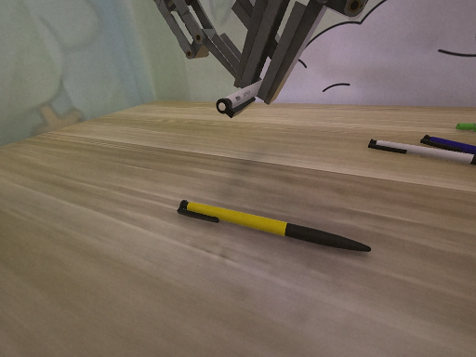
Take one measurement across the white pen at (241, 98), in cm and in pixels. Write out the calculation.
Real size ≈ 1.3 cm
Edges: (238, 91), (246, 108)
Apparent size = √((246 - 238)² + (108 - 91)²) = 19 px
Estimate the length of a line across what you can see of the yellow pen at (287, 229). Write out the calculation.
Real size ≈ 14.1 cm
Edges: (179, 206), (370, 248)
Apparent size = √((370 - 179)² + (248 - 206)²) = 196 px
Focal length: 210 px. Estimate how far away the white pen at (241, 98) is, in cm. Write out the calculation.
Distance = focal length · real size / apparent size = 210 · 1.3 / 19 = 14.4 cm
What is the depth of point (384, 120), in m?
0.347
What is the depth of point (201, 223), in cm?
17.0
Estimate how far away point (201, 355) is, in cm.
9.6
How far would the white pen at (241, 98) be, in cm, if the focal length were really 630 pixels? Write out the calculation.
Distance = focal length · real size / apparent size = 630 · 1.3 / 19 = 43.1 cm
